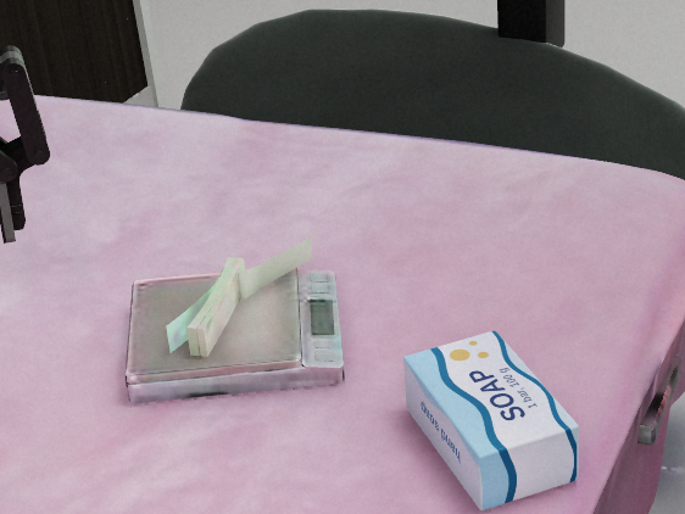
Estimate the distance between the camera and the silver digital scale at (302, 318). Roughly is fine.
It's roughly 0.94 m from the lens.
Distance from camera to pixel (193, 361): does it exceed 0.59 m?
yes
Give the depth of pixel (647, 328) relative to the camera. Roughly is fine.
Looks like 0.94 m.
Based on this photo, what's the distance between the silver digital scale at (302, 318) and pixel (647, 328)? Roughly is fine.
Roughly 0.20 m in a straight line.
